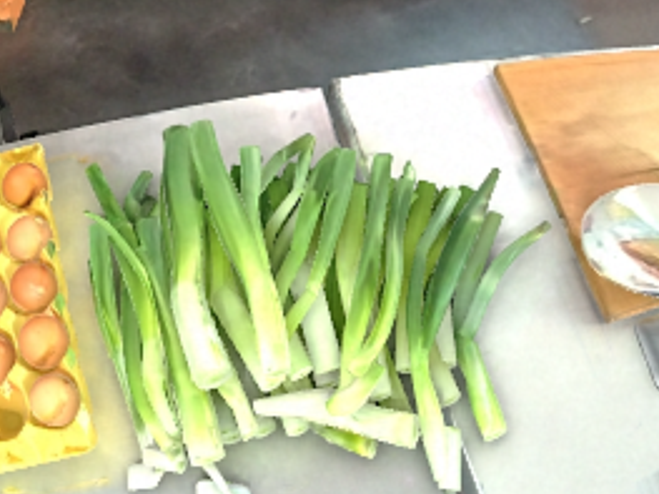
Distance, the yellow egg tray @ column 6, row 447 to the leek @ column 159, row 420?
[A] 0.137 metres [B] 0.245 metres
A
I'd like to know which is nearer the camera: the yellow egg tray @ column 6, row 447 or point column 477, row 269.
[A] the yellow egg tray @ column 6, row 447 [B] point column 477, row 269
A
How far is point column 304, row 191 from me, looking through this camera?
[A] 1.194 metres [B] 0.655 metres
B
Camera-to-leek @ column 159, row 420 range?
[A] 0.303 metres [B] 1.174 metres [C] 0.596 metres
C
